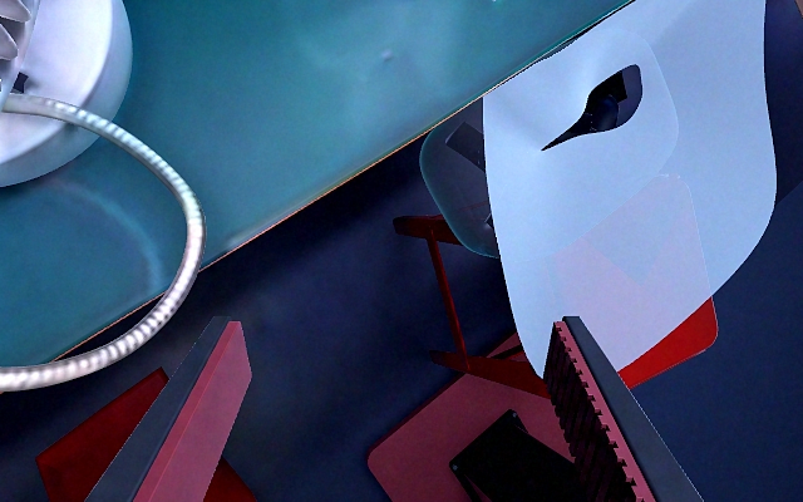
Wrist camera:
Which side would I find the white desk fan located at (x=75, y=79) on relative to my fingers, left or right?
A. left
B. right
A.

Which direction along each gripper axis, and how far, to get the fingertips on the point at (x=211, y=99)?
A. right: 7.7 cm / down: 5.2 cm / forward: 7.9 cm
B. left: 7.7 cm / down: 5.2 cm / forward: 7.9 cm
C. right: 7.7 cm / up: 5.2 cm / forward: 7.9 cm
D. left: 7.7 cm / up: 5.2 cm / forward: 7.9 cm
D.

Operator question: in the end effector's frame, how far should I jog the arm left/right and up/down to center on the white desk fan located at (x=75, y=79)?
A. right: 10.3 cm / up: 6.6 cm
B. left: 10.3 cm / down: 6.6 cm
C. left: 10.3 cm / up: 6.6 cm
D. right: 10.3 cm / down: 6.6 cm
C.

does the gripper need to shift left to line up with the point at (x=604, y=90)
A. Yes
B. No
B.

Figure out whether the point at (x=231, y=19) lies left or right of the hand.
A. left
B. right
A.

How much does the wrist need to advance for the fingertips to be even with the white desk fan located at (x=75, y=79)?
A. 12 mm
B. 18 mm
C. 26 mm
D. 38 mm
D.

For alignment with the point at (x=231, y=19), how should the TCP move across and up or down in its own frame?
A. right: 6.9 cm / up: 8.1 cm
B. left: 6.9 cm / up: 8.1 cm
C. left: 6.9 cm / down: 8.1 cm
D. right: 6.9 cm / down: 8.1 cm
B.

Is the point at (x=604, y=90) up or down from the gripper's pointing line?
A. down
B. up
B.

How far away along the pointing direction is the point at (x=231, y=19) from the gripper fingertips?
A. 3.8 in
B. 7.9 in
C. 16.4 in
A.

